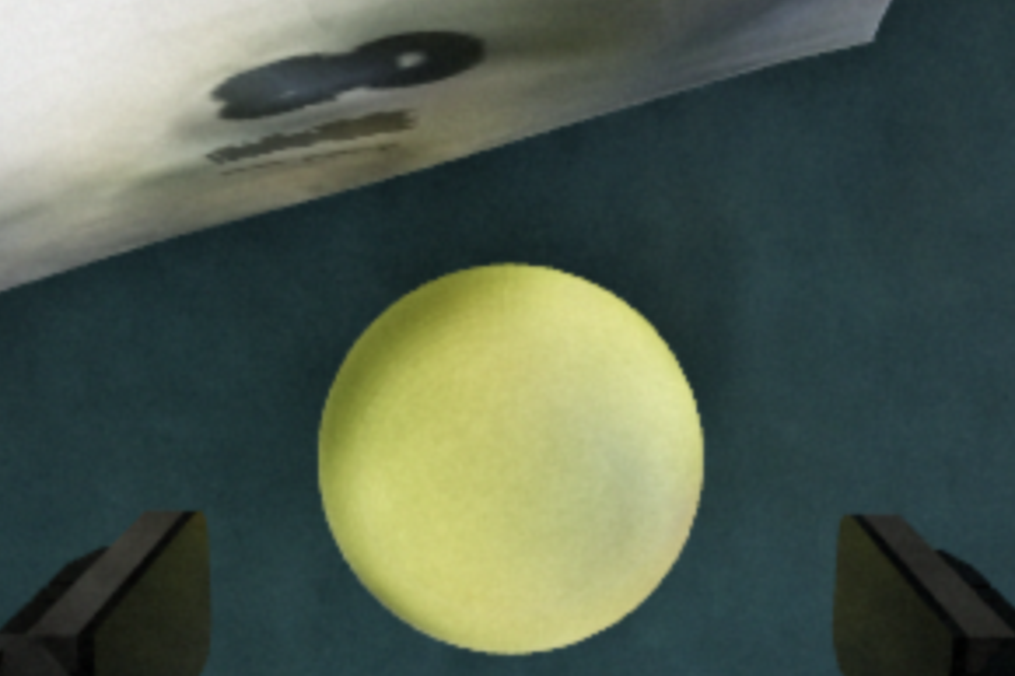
Would a ruler show the yellow ball @ (509, 429) as wider than 10 cm? Write 1 for yes and 0 for no.
=> 0
What depth would a depth sensor at the camera report for the yellow ball @ (509, 429) (centimeters)? Roughly is fine. Tell me briefly.
=> It's about 15 cm away.
